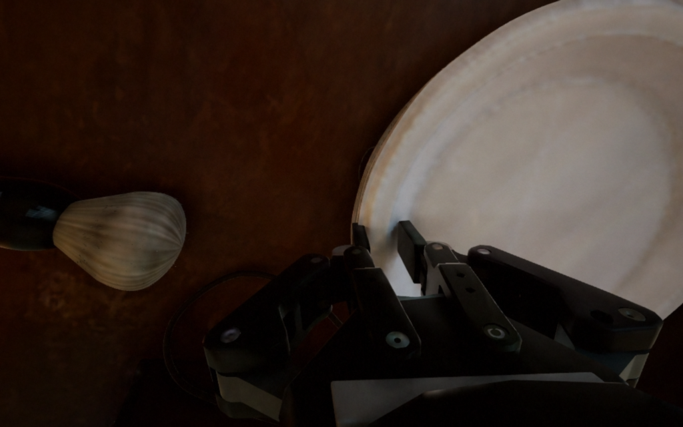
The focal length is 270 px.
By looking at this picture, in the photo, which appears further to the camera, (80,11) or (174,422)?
(174,422)

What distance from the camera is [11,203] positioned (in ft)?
0.388

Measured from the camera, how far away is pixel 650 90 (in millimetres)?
158

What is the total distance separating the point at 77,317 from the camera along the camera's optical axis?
0.188 meters

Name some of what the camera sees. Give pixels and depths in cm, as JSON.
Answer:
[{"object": "dark cable", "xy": [199, 293], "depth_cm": 19.7}]

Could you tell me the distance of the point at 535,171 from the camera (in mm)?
174

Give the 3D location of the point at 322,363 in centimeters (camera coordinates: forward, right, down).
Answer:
(7.0, -0.5, 3.9)

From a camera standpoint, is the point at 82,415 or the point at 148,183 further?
the point at 82,415

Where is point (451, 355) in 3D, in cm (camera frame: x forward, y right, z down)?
(7.0, 2.9, 3.7)

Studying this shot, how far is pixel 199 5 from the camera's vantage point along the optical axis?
12.6 centimetres

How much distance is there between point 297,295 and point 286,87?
0.370ft

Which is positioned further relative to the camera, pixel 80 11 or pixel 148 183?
pixel 148 183

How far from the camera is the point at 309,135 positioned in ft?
0.545

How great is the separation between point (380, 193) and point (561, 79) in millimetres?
123

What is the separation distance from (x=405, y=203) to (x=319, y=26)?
107 mm

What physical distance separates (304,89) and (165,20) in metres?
0.069

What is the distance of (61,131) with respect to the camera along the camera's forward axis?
13.6 cm

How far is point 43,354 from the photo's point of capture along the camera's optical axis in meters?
0.196
